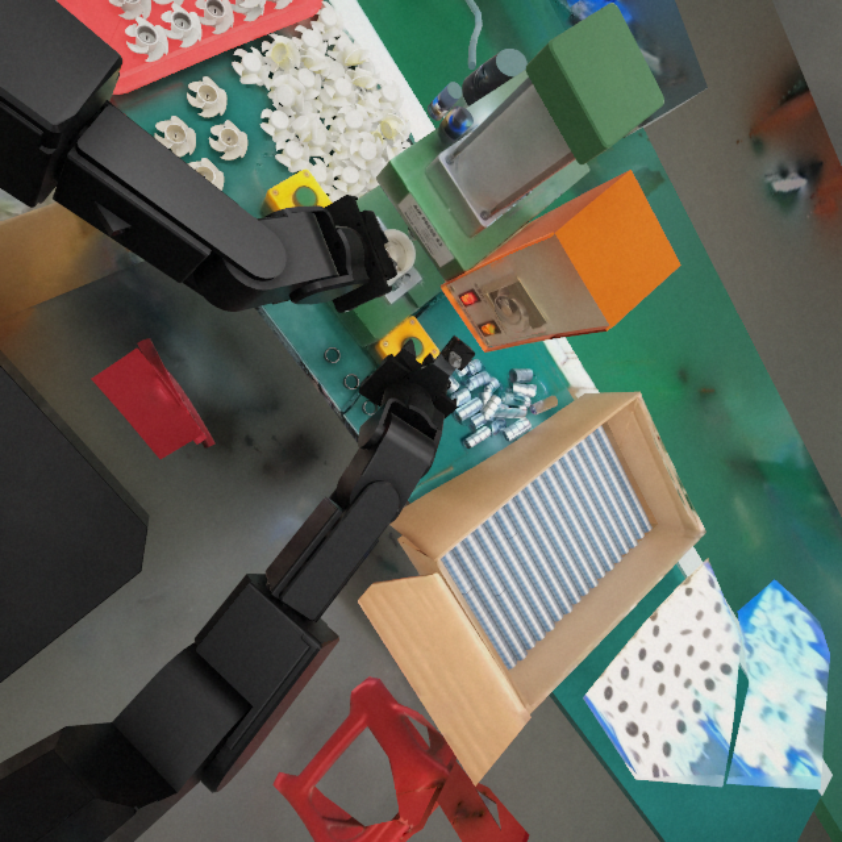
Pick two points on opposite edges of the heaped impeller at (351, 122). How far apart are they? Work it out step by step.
Physical span ≈ 4.5 cm
Edges: (336, 122), (370, 122)
Span in pixels = 370 − 336 = 34 px
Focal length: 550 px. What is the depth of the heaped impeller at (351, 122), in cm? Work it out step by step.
Distance from the camera = focal length × physical span / span in pixels = 550 × 4.5 / 34 = 72.8 cm
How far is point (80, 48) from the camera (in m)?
0.33
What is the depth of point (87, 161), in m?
0.36
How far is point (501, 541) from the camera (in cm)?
81.7
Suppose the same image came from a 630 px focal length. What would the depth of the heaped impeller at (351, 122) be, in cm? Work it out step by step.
Distance from the camera = focal length × physical span / span in pixels = 630 × 4.5 / 34 = 83.4 cm
